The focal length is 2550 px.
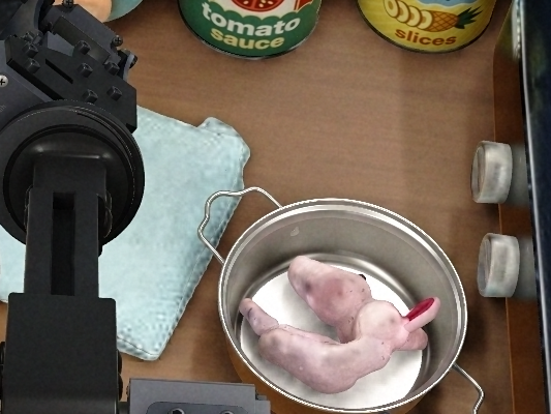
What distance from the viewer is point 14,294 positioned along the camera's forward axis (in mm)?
661

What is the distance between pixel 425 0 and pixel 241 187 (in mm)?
119

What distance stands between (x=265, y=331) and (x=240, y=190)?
0.062 meters

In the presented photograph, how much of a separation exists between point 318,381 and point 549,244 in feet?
0.354

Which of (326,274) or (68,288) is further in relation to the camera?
(326,274)

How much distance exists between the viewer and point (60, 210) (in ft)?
2.445

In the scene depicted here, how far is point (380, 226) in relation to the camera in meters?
1.063

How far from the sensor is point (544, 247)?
102.1 cm

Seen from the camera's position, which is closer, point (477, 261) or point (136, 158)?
point (136, 158)

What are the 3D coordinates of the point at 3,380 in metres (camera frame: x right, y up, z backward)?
(-0.066, -0.042, -0.615)

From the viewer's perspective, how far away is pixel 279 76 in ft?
3.718

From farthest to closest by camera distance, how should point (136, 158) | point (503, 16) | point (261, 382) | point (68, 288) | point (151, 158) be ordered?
point (503, 16) > point (151, 158) > point (261, 382) > point (136, 158) > point (68, 288)

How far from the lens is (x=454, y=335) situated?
1.035m

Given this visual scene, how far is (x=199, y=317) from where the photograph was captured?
41.63 inches

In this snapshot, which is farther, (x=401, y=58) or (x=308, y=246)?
(x=401, y=58)

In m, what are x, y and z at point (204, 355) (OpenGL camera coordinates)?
(-0.029, -0.061, -1.047)

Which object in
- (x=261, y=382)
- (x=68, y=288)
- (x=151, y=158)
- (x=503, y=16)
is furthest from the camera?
(x=503, y=16)

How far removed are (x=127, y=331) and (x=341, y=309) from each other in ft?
0.287

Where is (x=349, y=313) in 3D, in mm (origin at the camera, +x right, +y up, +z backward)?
(30, -43, -1039)

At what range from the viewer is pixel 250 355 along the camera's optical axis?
3.444 feet

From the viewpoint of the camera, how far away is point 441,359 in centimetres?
104.5

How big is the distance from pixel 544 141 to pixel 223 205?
138mm

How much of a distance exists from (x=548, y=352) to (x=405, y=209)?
0.132 meters
